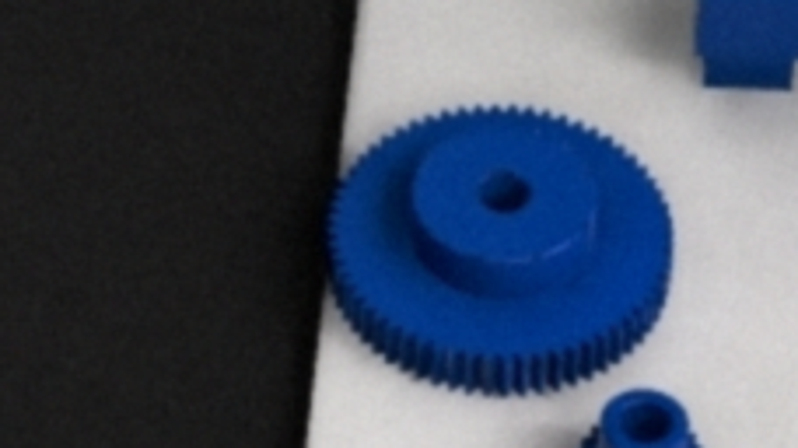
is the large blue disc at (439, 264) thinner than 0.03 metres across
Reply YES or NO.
NO.

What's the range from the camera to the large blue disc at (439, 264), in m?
Around 1.21 metres.

